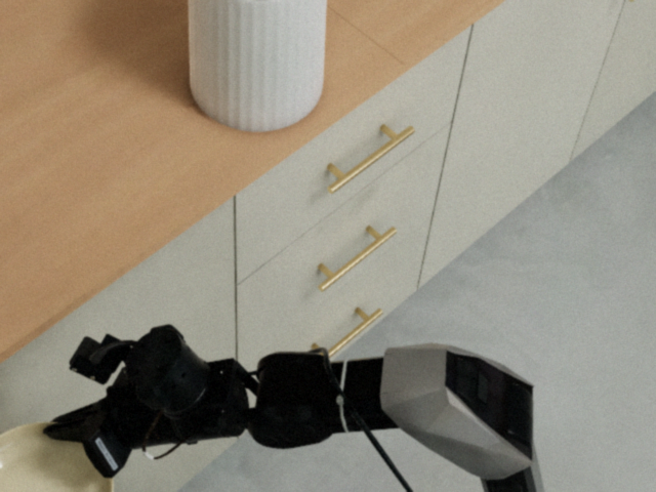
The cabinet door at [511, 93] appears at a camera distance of 1.83 m.
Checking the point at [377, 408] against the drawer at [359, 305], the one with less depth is the point at [377, 408].
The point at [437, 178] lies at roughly 1.83 m from the camera.
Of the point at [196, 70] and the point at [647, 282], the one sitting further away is the point at [647, 282].
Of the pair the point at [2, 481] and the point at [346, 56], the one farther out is the point at [346, 56].
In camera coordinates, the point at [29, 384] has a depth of 1.33 m.
